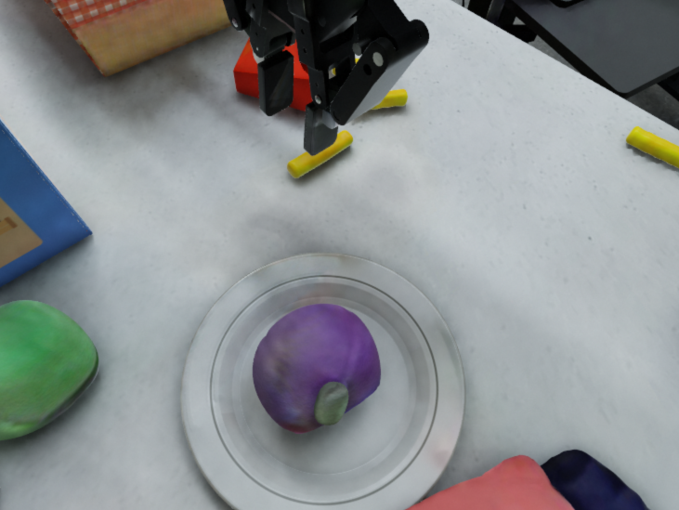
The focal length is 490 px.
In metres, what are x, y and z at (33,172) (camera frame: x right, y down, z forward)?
(-0.167, -0.045, 0.272)

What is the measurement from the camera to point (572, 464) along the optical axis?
0.273 metres

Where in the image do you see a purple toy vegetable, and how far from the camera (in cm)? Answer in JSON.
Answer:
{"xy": [338, 348], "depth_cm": 23.9}

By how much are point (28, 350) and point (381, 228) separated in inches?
8.67

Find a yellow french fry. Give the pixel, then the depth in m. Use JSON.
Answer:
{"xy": [668, 153], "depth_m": 0.380}

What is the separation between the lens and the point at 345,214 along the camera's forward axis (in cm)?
35.1

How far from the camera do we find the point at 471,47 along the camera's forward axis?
440 millimetres

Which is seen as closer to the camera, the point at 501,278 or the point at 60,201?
the point at 60,201

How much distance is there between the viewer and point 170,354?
0.298 meters

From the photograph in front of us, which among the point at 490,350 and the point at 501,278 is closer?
the point at 490,350

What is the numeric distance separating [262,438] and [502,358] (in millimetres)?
152

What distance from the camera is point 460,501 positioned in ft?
0.800

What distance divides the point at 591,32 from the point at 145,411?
694 millimetres

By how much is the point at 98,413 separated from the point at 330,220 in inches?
7.29

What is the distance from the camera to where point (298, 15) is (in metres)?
0.216

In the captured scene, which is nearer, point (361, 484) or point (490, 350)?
point (361, 484)

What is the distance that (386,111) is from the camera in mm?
399

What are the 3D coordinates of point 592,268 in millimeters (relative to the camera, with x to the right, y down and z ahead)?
(175, 9, 340)

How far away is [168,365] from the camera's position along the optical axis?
295mm
